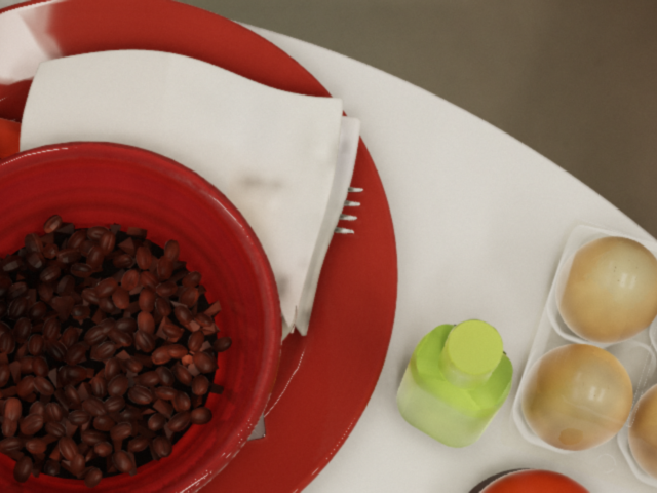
Compare the depth of the surface at (106, 82) and the green bottle at pixel (458, 363); which is closer to the camera?
A. the green bottle at pixel (458, 363)
B. the surface at (106, 82)

A. the green bottle at pixel (458, 363)

How far away from the viewer does the surface at (7, 233) sit?
A. 77 cm
B. 49 cm
C. 31 cm

A. 77 cm

How far is the surface at (293, 416) from me, looking through this camera?
A. 107 cm
B. 76 cm

B. 76 cm

The surface at (102, 471): less than 40 cm from camera?
A. Yes
B. No

B. No

Does the surface at (295, 4) appear closer to the camera than the surface at (387, 454) in this picture?
A. Yes
B. No

B. No

Distance of the green bottle at pixel (458, 363) relative to the surface at (102, 471)?
A. 17 cm
B. 52 cm
C. 30 cm
D. 93 cm

A. 17 cm

